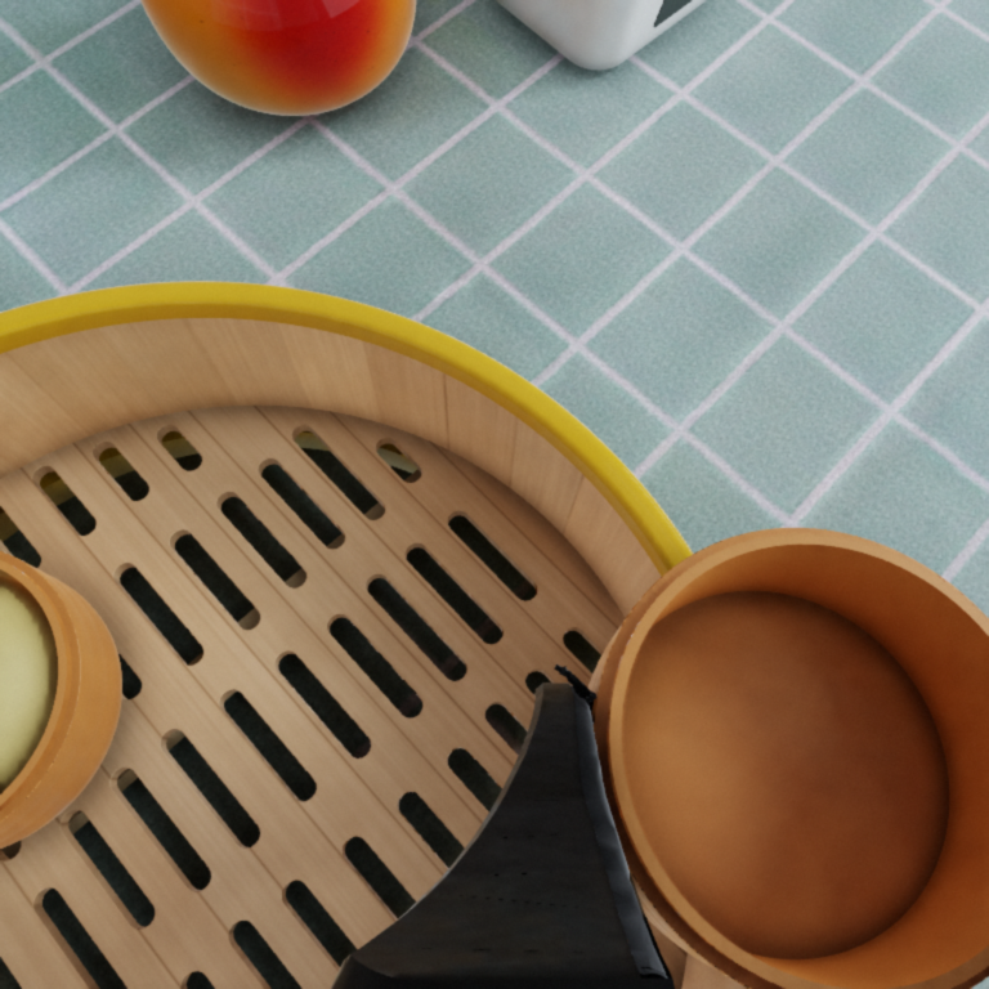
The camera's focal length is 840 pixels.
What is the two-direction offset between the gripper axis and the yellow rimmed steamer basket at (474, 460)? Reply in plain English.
You'd move 48 mm to the left and 15 mm up.
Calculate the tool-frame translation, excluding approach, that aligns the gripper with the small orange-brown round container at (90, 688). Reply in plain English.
The alignment correction needed for the small orange-brown round container at (90, 688) in the tool frame is 125 mm to the left and 17 mm down.
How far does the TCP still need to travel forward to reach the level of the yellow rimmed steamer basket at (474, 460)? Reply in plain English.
Roughly 94 mm.
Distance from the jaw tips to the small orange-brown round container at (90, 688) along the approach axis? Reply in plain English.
Approx. 41 mm.
